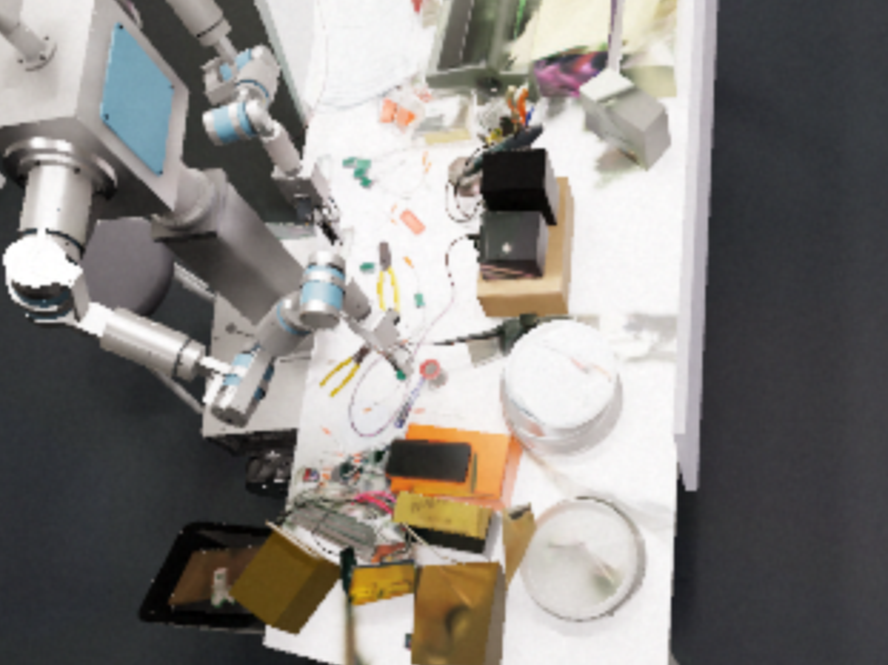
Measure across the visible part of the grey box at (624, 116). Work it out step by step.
Actual span ≈ 21.5 cm
Opposite edges: (582, 85), (669, 148)
Span in the image = √((669 − 582)² + (148 − 85)²) = 107 px
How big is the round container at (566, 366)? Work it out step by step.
Actual span ≈ 20.9 cm
Opposite edges: (506, 373), (616, 373)
Span in the image = 616 − 506 = 110 px
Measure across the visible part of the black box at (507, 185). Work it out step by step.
Actual span ≈ 14.5 cm
Opposite edges: (479, 185), (556, 185)
Span in the image = 556 − 479 = 77 px
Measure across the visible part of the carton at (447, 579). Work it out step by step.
Actual span ≈ 17.0 cm
Opposite edges: (414, 571), (507, 593)
Span in the image = √((507 − 414)² + (593 − 571)²) = 96 px
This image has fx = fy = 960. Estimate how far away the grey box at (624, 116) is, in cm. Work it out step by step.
Distance = focal length × actual span ÷ span in the image = 960 × 21.5 ÷ 107 = 192.9 cm
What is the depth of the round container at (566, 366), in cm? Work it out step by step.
Distance = focal length × actual span ÷ span in the image = 960 × 20.9 ÷ 110 = 182.4 cm
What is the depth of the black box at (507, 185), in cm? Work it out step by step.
Distance = focal length × actual span ÷ span in the image = 960 × 14.5 ÷ 77 = 180.8 cm
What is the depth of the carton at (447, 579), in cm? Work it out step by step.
Distance = focal length × actual span ÷ span in the image = 960 × 17.0 ÷ 96 = 170.0 cm
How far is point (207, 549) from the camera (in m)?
2.39
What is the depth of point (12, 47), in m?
1.58
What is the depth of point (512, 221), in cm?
181.6
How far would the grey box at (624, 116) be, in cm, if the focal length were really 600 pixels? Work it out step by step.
Distance = focal length × actual span ÷ span in the image = 600 × 21.5 ÷ 107 = 120.6 cm
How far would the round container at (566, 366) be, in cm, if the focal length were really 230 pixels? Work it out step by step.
Distance = focal length × actual span ÷ span in the image = 230 × 20.9 ÷ 110 = 43.7 cm
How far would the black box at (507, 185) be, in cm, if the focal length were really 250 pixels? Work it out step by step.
Distance = focal length × actual span ÷ span in the image = 250 × 14.5 ÷ 77 = 47.1 cm
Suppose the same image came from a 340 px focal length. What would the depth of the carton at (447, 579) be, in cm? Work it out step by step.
Distance = focal length × actual span ÷ span in the image = 340 × 17.0 ÷ 96 = 60.2 cm
